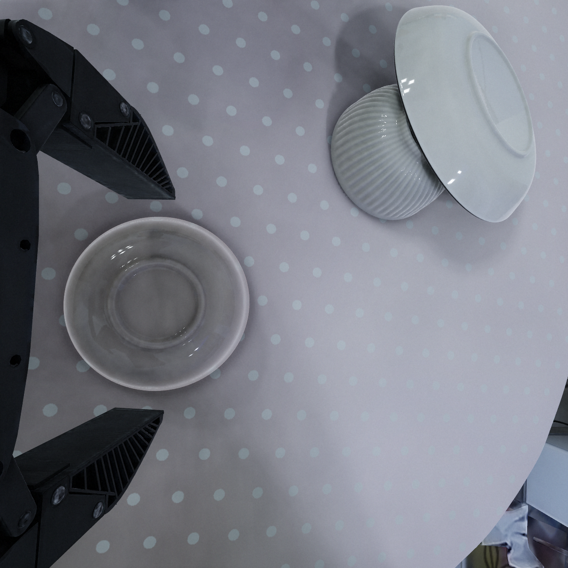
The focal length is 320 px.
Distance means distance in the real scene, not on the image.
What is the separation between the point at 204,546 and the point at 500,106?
42.8 cm

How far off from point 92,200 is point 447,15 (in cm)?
31.2

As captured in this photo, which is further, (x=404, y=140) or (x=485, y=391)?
(x=485, y=391)

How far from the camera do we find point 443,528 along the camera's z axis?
1.025ft

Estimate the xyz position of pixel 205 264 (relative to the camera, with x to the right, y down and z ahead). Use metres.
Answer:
(-0.047, -0.012, 0.191)

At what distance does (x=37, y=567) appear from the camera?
0.294ft

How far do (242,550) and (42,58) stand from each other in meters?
0.322

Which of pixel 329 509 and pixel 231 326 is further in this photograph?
pixel 329 509

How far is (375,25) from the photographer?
31.8 centimetres

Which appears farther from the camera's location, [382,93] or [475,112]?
[382,93]

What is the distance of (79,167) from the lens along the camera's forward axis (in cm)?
12.9

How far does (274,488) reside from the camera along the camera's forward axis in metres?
0.265

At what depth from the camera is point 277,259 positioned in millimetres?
275

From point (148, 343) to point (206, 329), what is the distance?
0.032 m

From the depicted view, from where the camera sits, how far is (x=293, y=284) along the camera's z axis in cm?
27.9

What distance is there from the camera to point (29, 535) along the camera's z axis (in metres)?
0.088

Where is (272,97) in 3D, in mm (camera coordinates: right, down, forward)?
(-10, -163, 281)

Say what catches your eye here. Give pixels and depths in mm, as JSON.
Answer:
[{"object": "pinkish-grey bowl", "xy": [160, 270], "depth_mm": 181}, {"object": "white plate", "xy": [462, 86], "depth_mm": 240}]
